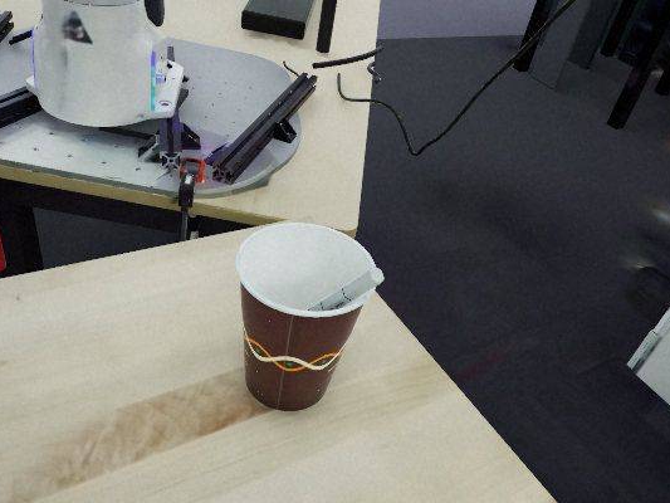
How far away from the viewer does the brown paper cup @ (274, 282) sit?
42.0 cm
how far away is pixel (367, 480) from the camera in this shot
38.1 cm
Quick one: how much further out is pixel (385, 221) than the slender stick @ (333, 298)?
181.6 cm
